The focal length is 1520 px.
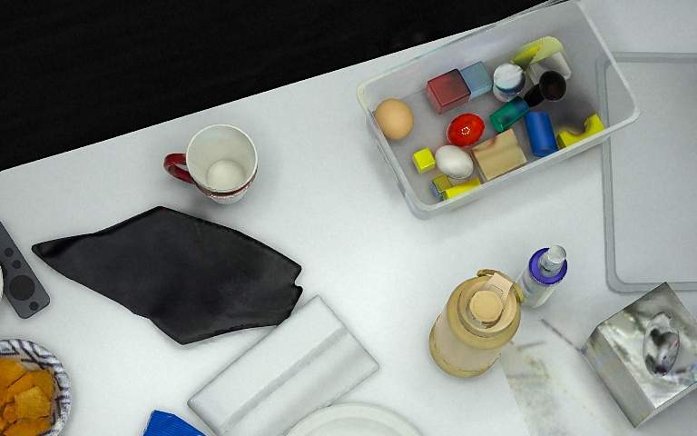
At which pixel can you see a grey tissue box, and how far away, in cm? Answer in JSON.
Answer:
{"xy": [643, 364], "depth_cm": 188.4}

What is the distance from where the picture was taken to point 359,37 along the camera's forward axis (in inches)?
116.41

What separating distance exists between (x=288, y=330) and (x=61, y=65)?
3.704 ft

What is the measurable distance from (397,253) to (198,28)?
1.05 m

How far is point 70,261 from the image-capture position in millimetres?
2003

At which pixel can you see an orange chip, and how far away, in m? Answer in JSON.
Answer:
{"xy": [24, 402], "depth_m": 1.943}

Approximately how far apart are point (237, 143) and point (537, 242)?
43.0 cm

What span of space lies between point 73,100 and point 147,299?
98.0 cm

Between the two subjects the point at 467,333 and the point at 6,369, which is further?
the point at 6,369

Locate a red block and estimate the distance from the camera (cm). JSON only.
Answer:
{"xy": [456, 94], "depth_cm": 207.4}

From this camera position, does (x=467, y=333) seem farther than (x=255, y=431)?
No

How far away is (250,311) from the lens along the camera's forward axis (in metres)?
2.00

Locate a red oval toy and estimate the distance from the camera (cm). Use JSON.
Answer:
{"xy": [461, 129], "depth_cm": 205.7}

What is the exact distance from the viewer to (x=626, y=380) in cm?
190.9

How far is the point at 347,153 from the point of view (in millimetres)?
2083

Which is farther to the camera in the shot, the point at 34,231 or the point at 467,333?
the point at 34,231

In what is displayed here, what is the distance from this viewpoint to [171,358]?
1.99 metres

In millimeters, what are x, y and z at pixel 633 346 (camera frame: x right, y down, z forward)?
(355, 160, 1890)

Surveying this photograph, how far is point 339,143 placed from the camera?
2.09 metres

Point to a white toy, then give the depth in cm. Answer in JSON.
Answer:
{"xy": [459, 158], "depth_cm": 206.0}

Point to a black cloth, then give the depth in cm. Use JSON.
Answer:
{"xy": [144, 272], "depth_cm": 200.5}

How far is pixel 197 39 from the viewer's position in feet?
9.63

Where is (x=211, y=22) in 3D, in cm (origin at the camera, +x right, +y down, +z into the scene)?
(-26.5, -38.0, 294.8)
